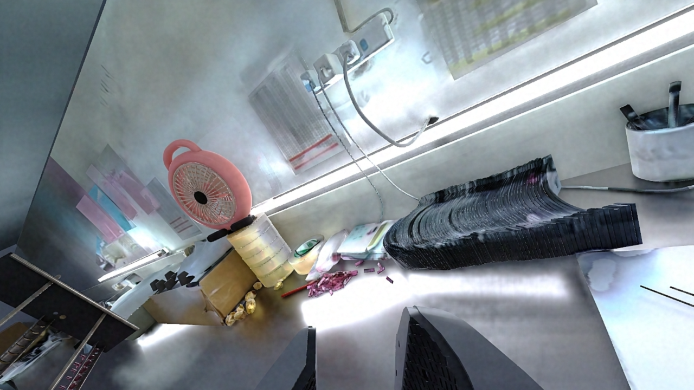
Q: The spot at pixel (x=635, y=344) vs the pink desk fan at (x=190, y=175), which is nearer the lens?
A: The spot at pixel (x=635, y=344)
Q: Depth of the spot at pixel (x=75, y=310) from the viewer?
A: 35.4cm
Q: I want to know how far the spot at pixel (x=648, y=357) is from the camera.
A: 18.8cm
Q: If you stretched a string from the pink desk fan at (x=190, y=175) straight to the spot at pixel (x=648, y=357), how long would it be?
A: 82.3cm
